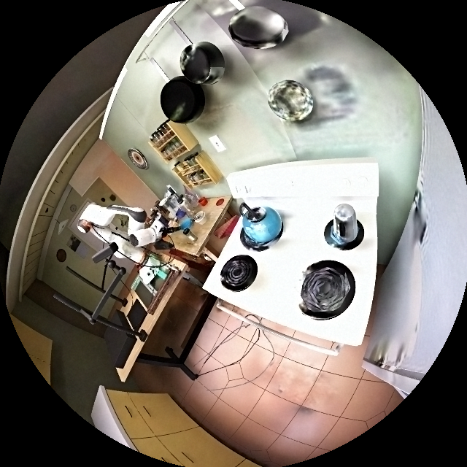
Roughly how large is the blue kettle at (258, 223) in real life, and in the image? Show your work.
True size ≈ 19.6 cm
Opposite edges: (242, 220), (281, 227)
Size in pixels = √((281 - 242)² + (227 - 220)²) = 40 px
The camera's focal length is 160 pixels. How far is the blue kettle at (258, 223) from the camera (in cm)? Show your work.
Distance from the camera = focal length · true size / size in pixels = 160 · 19.6 / 40 = 78.4 cm
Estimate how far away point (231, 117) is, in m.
0.70
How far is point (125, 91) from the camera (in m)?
0.66
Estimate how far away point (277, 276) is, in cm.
66.4
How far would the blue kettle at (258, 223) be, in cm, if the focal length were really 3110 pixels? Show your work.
Distance from the camera = focal length · true size / size in pixels = 3110 · 19.6 / 40 = 1523.9 cm
